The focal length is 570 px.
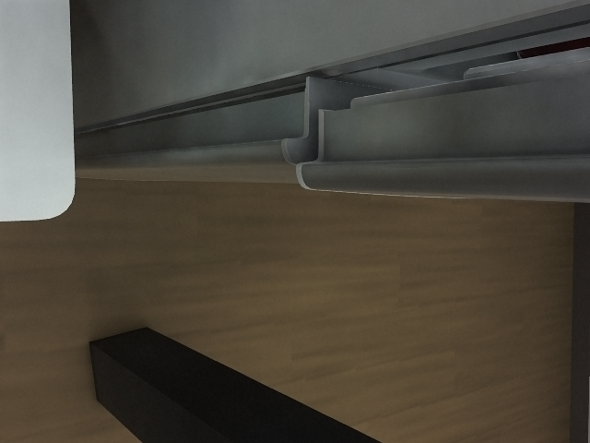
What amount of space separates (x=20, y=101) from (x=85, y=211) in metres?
0.804

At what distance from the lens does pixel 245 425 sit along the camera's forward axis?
0.826 meters

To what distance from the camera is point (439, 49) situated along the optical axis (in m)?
0.296

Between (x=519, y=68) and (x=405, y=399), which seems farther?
(x=405, y=399)

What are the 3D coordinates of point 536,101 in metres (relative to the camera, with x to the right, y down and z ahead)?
(0.101, -0.050, 0.239)

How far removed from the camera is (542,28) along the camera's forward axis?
0.831 feet

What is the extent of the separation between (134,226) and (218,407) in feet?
1.973

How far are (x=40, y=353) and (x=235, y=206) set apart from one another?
0.586 m

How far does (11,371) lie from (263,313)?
0.642 m

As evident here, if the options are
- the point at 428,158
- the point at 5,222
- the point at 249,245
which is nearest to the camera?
the point at 428,158

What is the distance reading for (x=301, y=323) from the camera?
5.492ft

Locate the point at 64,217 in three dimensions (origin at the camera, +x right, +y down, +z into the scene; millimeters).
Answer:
(-511, -9, 1264)

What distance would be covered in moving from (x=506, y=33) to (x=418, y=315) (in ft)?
5.881

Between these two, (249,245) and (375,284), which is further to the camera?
(375,284)

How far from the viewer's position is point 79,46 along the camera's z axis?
2.567 ft

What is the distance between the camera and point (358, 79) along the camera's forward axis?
0.382 m

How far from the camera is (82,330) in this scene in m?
1.297

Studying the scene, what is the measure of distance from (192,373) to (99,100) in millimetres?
551

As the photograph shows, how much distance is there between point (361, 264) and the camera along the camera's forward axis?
1.808 metres

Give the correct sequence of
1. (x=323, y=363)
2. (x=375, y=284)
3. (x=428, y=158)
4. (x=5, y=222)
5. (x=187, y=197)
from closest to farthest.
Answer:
1. (x=428, y=158)
2. (x=5, y=222)
3. (x=187, y=197)
4. (x=323, y=363)
5. (x=375, y=284)

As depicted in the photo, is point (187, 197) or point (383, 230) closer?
point (187, 197)

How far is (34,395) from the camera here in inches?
48.90

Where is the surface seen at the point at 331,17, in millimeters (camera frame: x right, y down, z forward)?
(22, -123, 344)
